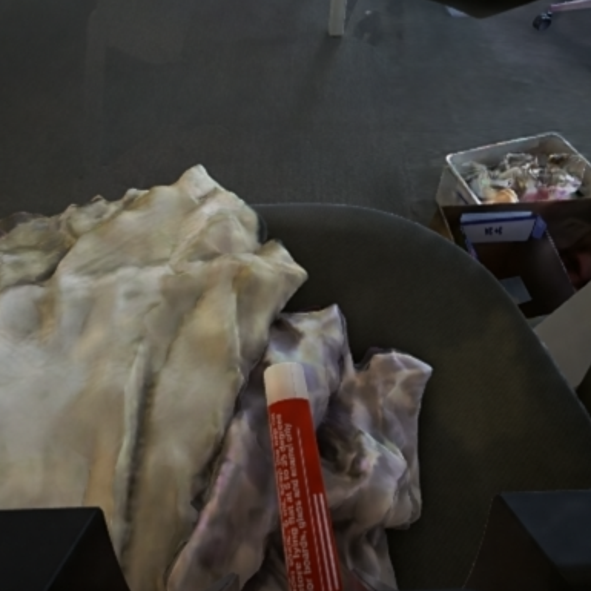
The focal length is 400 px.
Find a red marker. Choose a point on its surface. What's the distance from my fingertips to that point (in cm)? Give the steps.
Where the fingertips would meet: pixel (293, 582), depth ≈ 13.0 cm
Red marker: pixel (303, 568), depth ≈ 12.5 cm
Forward = object depth - fingertip depth = 12.5 - 13.0 = -0.5 cm
Right of the fingertips ≈ 0.3 cm
Down from the fingertips ≈ -0.9 cm
Straight-line distance = √(forward² + right² + down²) = √((-0.5)² + 0.3² + (-0.9)²) = 1.1 cm
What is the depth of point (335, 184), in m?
1.32
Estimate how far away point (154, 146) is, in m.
1.44
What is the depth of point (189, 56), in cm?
176.6
